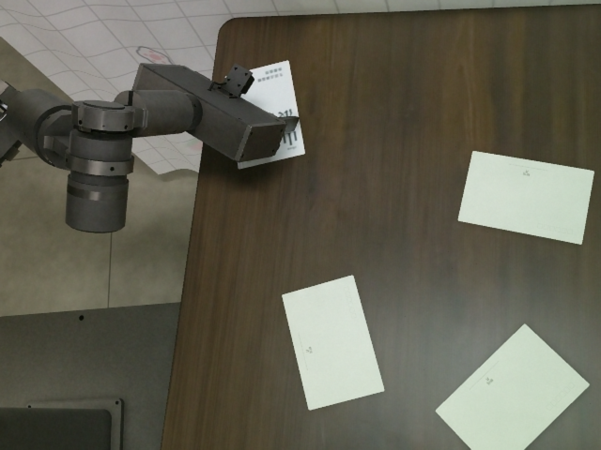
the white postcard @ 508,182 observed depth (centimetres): 79.6
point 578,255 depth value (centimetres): 75.9
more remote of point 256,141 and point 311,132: point 311,132
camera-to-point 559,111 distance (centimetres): 81.0
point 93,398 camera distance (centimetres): 116.5
